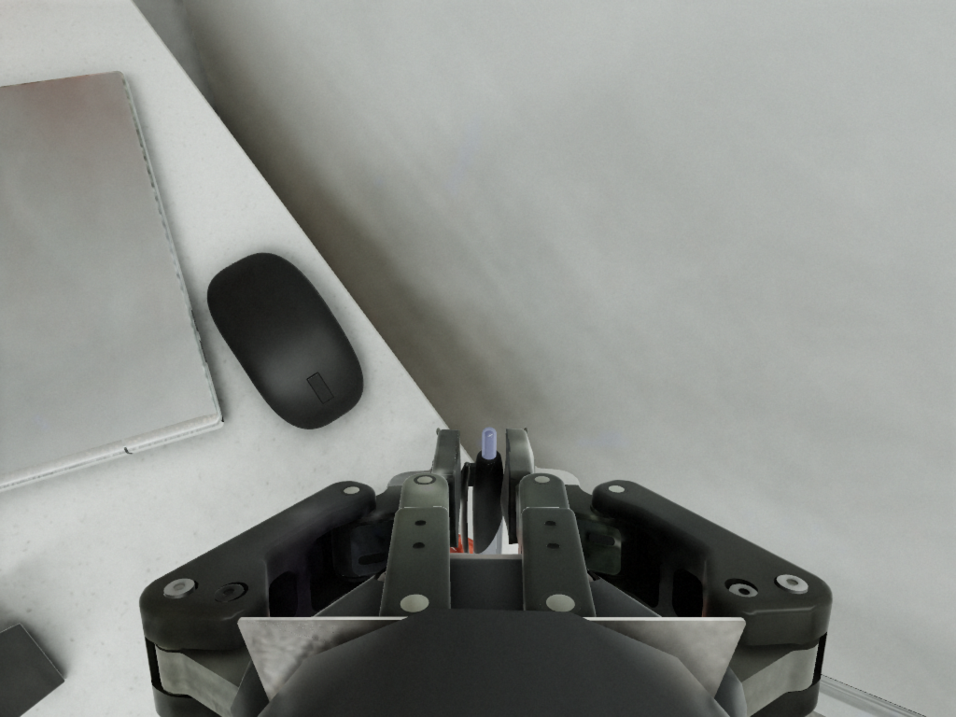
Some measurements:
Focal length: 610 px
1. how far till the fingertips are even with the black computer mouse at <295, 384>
6.2 inches in the pointing direction.
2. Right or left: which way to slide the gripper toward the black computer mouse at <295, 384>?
Left!
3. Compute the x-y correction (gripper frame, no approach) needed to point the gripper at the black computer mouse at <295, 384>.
You'd move 4.3 inches to the left and 0.7 inches down.
